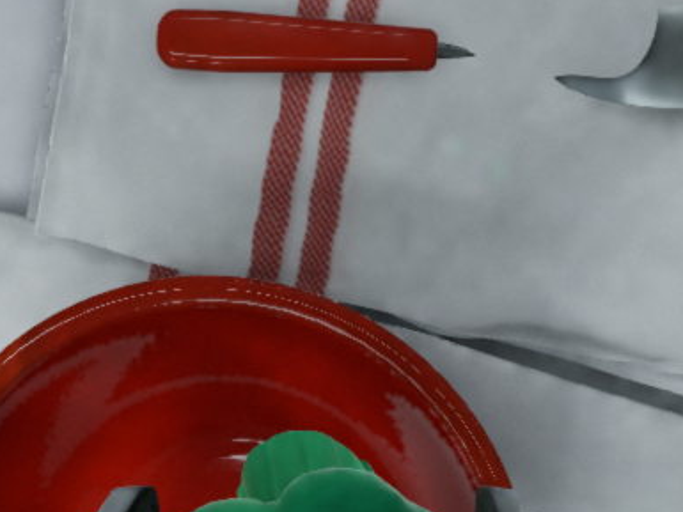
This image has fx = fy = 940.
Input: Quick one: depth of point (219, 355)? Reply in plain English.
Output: The camera sees point (219, 355) at a depth of 10.2 inches.
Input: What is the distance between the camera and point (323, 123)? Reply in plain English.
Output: Point (323, 123) lies at roughly 11.2 inches from the camera.
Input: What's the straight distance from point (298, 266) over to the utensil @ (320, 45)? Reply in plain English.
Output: The distance of point (298, 266) from the utensil @ (320, 45) is about 2.6 inches.
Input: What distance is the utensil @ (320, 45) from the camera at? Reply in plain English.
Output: The estimated depth of the utensil @ (320, 45) from the camera is 11.1 inches.
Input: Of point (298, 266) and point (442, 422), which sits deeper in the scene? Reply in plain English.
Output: Comparing point (298, 266) with point (442, 422), the object at greater depth is point (298, 266).
